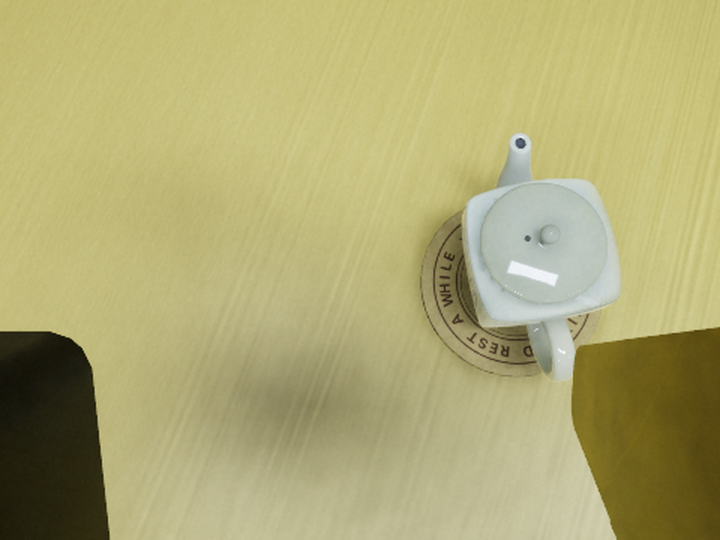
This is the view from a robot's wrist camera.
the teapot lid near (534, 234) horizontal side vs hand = Right
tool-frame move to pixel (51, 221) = 6.7 inches left, 0.0 inches up and 8.9 inches forward
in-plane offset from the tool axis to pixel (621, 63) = 6.0 inches right and 3.5 inches up
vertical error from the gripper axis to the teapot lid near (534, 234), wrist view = 0.2 inches up
